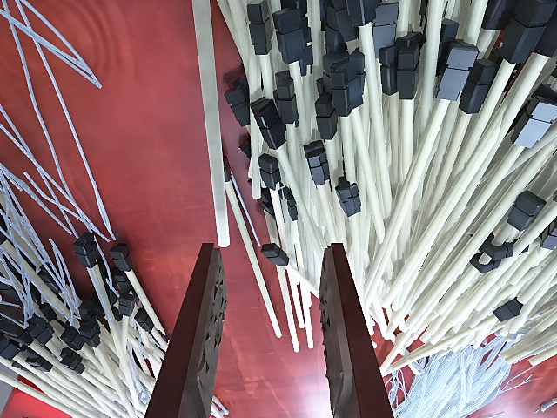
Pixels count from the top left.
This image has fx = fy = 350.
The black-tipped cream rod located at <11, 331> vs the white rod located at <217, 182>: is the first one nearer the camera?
no
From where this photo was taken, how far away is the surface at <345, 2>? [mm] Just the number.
139
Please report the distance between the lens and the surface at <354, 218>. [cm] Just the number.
20.2
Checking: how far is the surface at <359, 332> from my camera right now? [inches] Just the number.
3.1
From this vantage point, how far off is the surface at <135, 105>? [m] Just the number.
0.206
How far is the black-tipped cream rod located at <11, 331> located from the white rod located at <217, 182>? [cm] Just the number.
22.3
